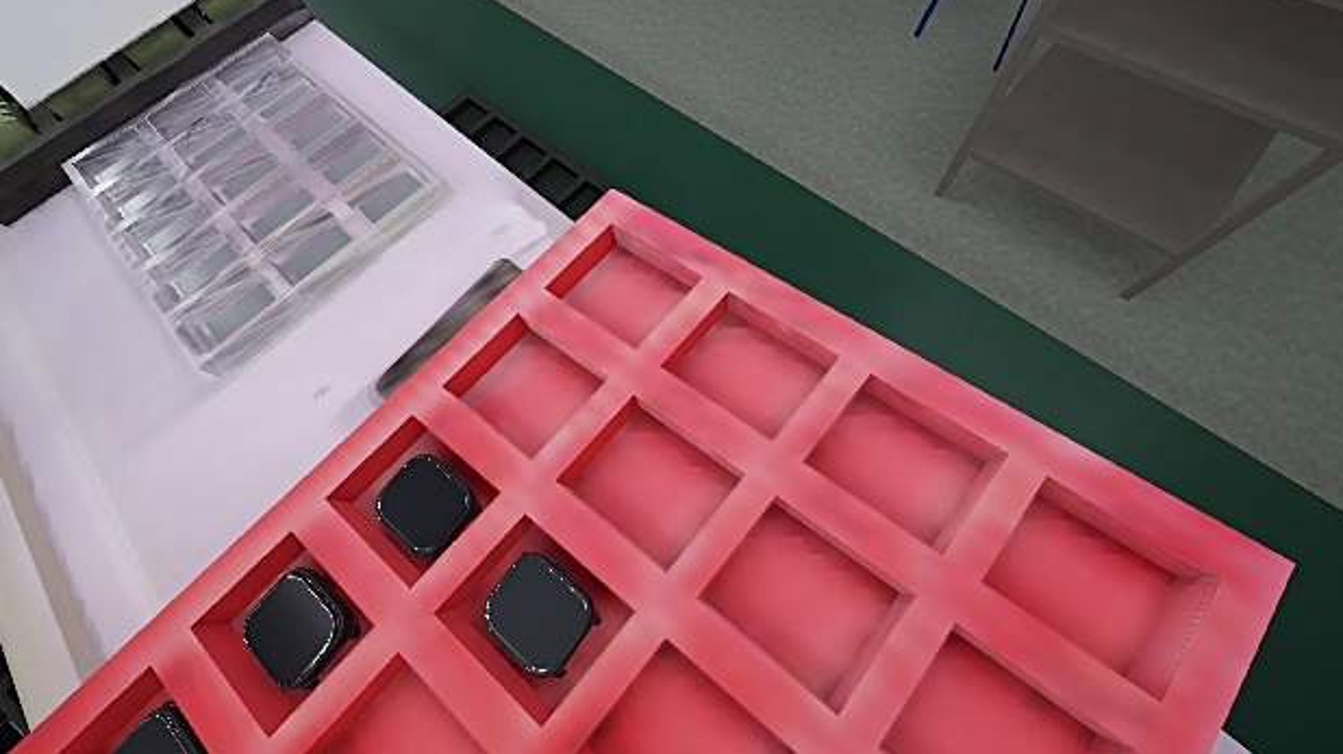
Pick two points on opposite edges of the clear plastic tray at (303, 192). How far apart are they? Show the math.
True span ≈ 21.5 cm
Opposite edges: (137, 276), (354, 104)
Apparent span = √((354 − 137)² + (276 − 104)²) = 277 px
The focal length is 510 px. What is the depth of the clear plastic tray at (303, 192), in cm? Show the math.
Depth = focal length × true span ÷ apparent span = 510 × 21.5 ÷ 277 = 39.6 cm
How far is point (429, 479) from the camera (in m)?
0.250
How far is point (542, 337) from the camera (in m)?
0.291
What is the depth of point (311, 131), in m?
0.467
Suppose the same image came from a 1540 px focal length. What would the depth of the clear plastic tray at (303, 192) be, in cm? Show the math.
Depth = focal length × true span ÷ apparent span = 1540 × 21.5 ÷ 277 = 119.5 cm
